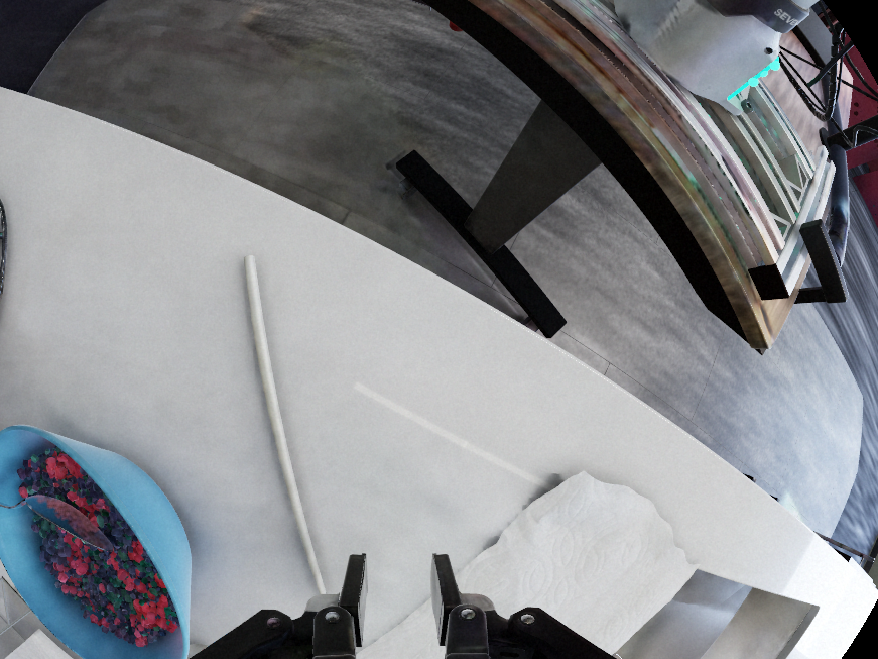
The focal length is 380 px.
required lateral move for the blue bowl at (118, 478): Left
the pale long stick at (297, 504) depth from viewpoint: 19 centimeters
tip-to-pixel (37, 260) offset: Left by 27 centimeters, up by 16 centimeters, forward by 6 centimeters
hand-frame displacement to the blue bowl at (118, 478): Left by 14 centimeters, up by 3 centimeters, forward by 1 centimeter
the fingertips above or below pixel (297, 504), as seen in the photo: Below
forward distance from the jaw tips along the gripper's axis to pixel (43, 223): 6 centimeters
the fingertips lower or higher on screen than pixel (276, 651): Higher
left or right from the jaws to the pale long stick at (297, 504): Left
